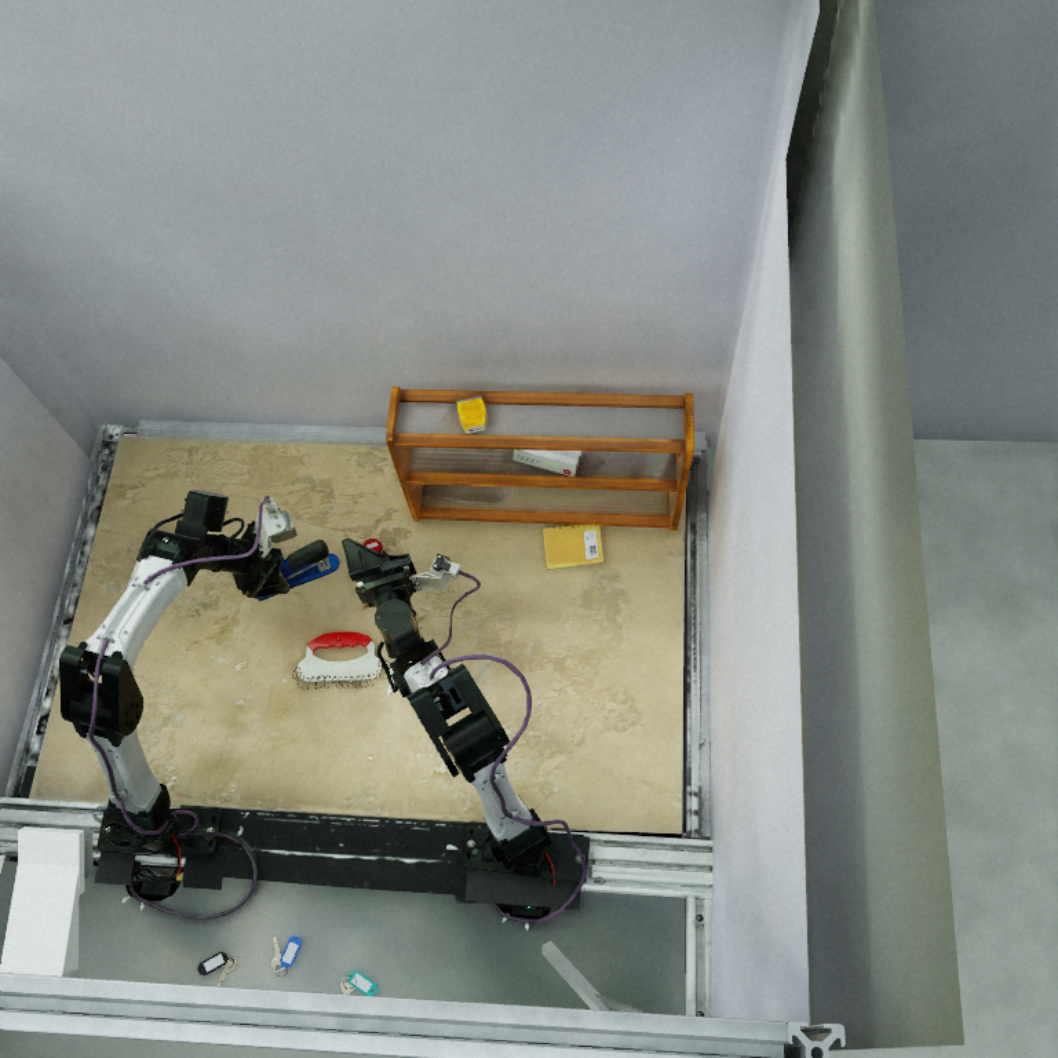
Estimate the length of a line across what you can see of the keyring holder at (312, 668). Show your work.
Actual size ≈ 8.6 cm
Opposite edges: (338, 632), (338, 680)
Apparent size = 680 - 632 = 48 px
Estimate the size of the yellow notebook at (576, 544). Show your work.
Actual size ≈ 10.2 cm
Opposite edges: (545, 548), (601, 542)
Apparent size = √((601 - 545)² + (548 - 542)²) = 56 px
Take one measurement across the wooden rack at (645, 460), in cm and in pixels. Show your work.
Actual size ≈ 49.5 cm
Opposite edges: (389, 455), (691, 462)
Apparent size = √((691 - 389)² + (462 - 455)²) = 302 px
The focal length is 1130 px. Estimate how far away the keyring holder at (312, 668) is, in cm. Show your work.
Distance from the camera = focal length · actual size / apparent size = 1130 · 8.6 / 48 = 202.5 cm
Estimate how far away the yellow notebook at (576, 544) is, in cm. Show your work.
Distance from the camera = focal length · actual size / apparent size = 1130 · 10.2 / 56 = 205.8 cm
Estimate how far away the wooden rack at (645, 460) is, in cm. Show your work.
Distance from the camera = focal length · actual size / apparent size = 1130 · 49.5 / 302 = 185.2 cm
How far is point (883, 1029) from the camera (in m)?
0.915
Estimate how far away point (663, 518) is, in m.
2.045
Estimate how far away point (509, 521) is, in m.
2.067
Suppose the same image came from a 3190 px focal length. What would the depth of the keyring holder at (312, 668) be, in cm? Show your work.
Distance from the camera = focal length · actual size / apparent size = 3190 · 8.6 / 48 = 571.5 cm
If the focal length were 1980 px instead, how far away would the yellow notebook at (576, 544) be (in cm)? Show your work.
Distance from the camera = focal length · actual size / apparent size = 1980 · 10.2 / 56 = 360.6 cm
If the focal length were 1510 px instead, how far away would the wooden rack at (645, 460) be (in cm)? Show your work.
Distance from the camera = focal length · actual size / apparent size = 1510 · 49.5 / 302 = 247.5 cm
